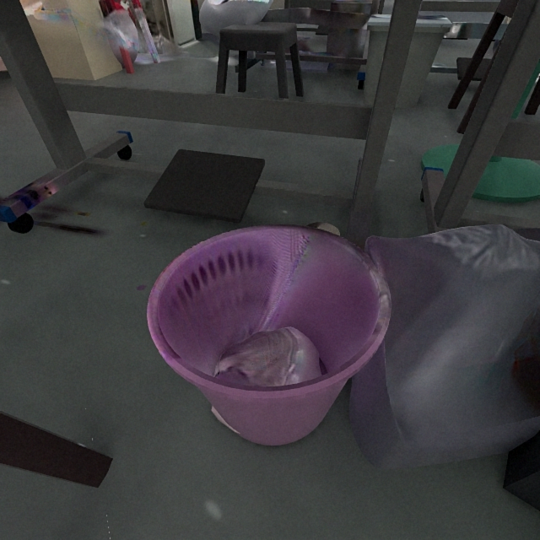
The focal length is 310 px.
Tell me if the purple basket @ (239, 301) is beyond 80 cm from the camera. no
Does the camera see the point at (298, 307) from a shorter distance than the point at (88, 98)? yes
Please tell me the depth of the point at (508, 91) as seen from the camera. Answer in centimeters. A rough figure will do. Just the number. 51
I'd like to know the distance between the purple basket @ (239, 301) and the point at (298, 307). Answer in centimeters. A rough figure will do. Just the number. 10
